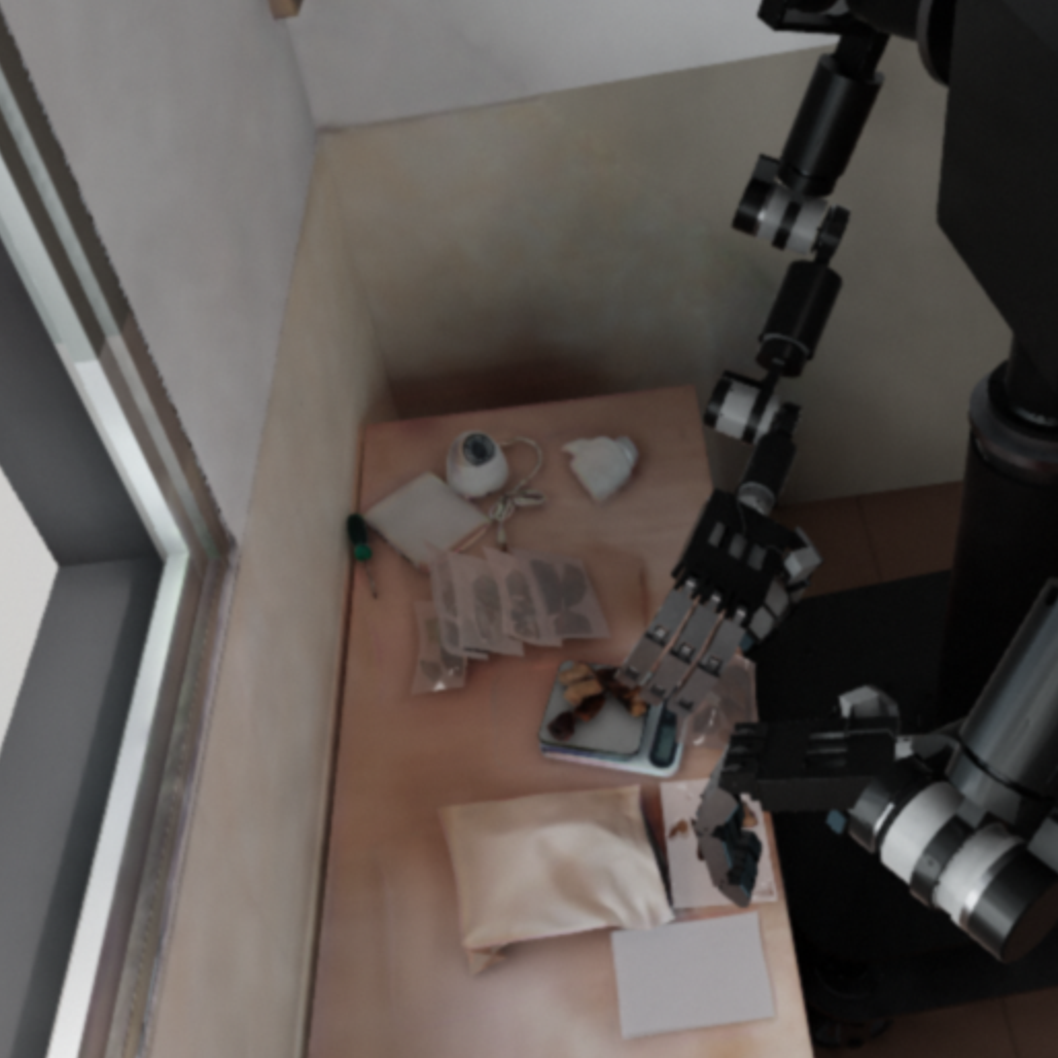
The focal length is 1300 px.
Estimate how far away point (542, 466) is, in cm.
195.1
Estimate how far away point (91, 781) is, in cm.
119.5
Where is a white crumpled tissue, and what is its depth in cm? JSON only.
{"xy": [608, 462], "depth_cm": 188.1}
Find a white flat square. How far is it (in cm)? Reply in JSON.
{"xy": [408, 515], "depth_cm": 191.2}
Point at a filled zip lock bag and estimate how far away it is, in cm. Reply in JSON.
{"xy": [560, 577], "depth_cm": 174.0}
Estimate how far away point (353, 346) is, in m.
2.102
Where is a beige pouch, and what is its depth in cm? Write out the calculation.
Position in the image: (610, 869)
Endpoints: (457, 890), (662, 853)
Size in the image = √((662 - 457)² + (890 - 853)²) = 208 px
True size ≈ 23.6 cm
Depth = focal length · true size / size in the image = 1300 · 23.6 / 208 = 147.5 cm
